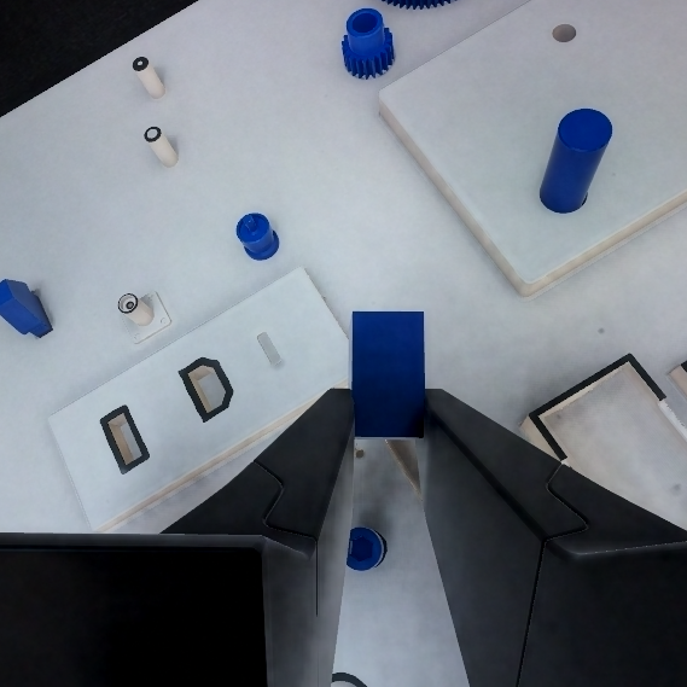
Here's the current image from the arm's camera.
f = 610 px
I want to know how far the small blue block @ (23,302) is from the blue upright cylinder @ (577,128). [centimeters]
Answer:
21.2 centimetres.
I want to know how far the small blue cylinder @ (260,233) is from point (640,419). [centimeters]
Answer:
15.3 centimetres.
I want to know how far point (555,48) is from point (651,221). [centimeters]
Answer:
8.0 centimetres.
